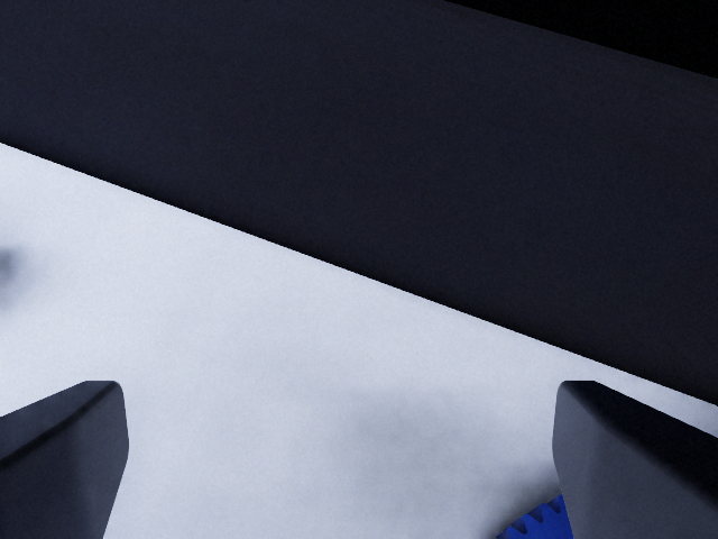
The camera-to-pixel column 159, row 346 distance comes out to 0.13 m.
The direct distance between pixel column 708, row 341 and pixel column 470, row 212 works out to 0.05 m.
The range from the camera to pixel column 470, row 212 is 0.15 m.
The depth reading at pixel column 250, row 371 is 0.13 m.
